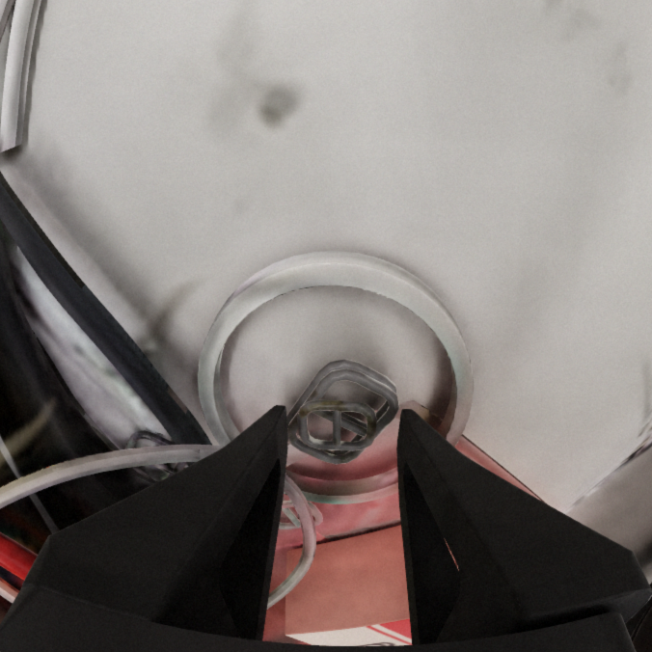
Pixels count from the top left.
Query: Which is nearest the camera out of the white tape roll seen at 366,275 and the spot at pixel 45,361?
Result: The white tape roll seen at 366,275
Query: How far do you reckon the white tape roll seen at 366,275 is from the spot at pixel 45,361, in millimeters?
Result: ~110 millimeters
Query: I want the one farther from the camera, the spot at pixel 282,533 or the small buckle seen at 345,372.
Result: The spot at pixel 282,533
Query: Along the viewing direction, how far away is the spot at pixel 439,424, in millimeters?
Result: ~130 millimeters
